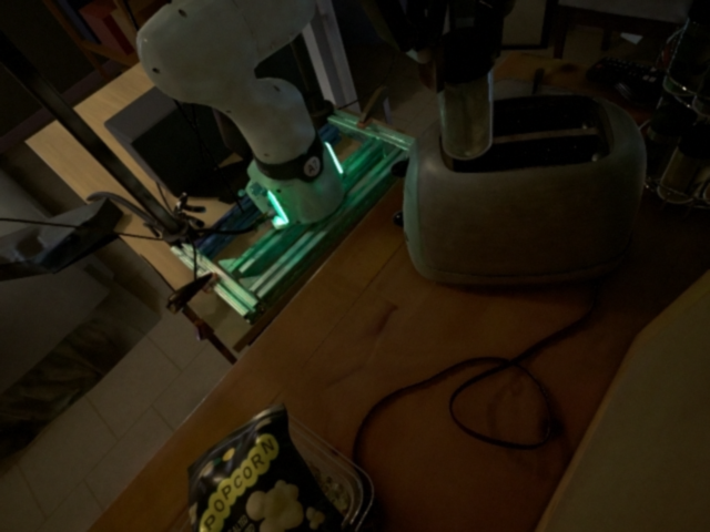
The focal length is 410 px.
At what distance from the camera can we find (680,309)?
354mm

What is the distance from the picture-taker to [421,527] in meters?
0.42

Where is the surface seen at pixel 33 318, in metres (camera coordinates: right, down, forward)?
(-1.125, 0.185, 1.436)

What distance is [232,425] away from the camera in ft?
1.70

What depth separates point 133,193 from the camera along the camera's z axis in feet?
2.48

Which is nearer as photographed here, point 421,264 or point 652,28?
point 421,264

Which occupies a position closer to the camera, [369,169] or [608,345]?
[608,345]

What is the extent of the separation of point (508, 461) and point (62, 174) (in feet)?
4.42

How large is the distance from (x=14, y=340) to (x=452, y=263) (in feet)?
5.30

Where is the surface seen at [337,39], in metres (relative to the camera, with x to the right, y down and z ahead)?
(-0.074, -0.980, 1.771)

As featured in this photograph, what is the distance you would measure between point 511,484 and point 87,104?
165.0cm

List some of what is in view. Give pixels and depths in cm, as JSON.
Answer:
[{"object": "silver toaster", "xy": [495, 220], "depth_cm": 43.1}, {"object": "power cord", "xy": [510, 362], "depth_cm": 47.1}]

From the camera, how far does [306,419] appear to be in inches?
19.69

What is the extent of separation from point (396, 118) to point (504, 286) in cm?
183.0

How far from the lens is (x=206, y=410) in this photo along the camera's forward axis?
53.5 centimetres

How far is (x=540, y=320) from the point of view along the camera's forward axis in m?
0.50

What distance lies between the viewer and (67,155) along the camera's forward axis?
4.075 feet

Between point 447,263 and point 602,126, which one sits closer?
point 602,126
